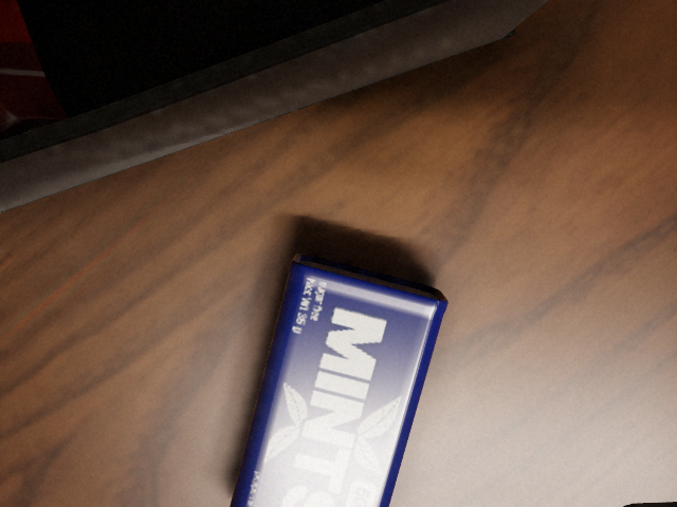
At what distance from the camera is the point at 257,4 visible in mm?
168

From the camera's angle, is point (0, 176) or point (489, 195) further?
point (489, 195)

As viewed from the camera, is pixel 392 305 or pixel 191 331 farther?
pixel 191 331

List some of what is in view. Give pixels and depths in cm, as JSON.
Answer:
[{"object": "small blue box", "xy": [346, 412], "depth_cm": 16.2}]

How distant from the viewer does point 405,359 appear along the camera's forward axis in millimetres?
161

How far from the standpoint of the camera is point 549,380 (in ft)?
0.603

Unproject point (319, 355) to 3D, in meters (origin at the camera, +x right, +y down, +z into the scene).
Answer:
(-0.005, 0.025, 0.161)

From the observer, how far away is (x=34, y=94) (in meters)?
0.146

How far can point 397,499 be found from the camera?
0.619 feet

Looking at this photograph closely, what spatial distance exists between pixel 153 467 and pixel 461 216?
0.113 m

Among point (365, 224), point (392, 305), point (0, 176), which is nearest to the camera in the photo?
point (0, 176)

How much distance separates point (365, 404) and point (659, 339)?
86 millimetres

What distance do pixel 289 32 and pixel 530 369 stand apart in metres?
0.112

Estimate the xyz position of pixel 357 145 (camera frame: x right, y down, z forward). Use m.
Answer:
(0.005, -0.029, 0.177)

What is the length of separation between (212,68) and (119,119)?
0.016 meters

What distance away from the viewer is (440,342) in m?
0.183

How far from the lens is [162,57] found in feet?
0.558

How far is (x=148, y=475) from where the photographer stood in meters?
0.189
